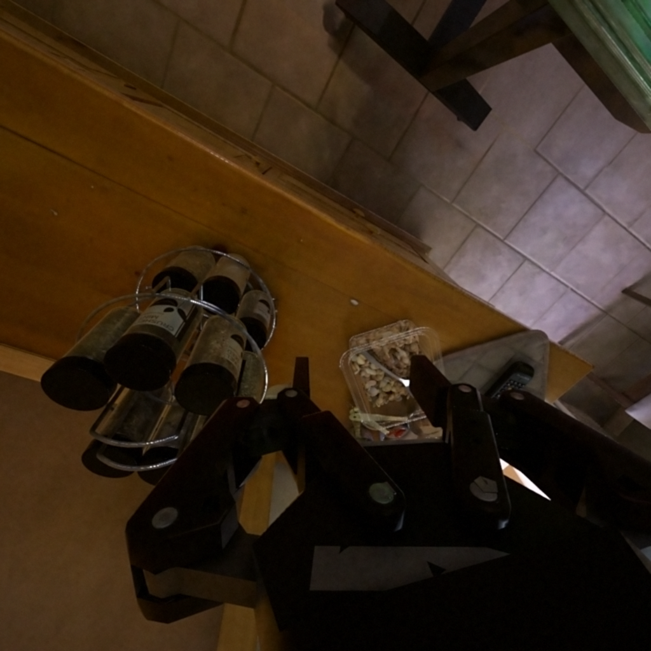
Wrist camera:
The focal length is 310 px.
| distance the surface at column 81, row 412 to the surface at column 488, row 217 | 1459 millimetres |
| the surface at column 170, row 30 depth value | 932 millimetres |
| the surface at column 590, row 570 depth from viewpoint | 36 millimetres |
| distance camera to the surface at column 643, row 409 | 1259 millimetres |
| the surface at column 643, row 409 → the surface at column 590, row 570 length | 1794 millimetres |
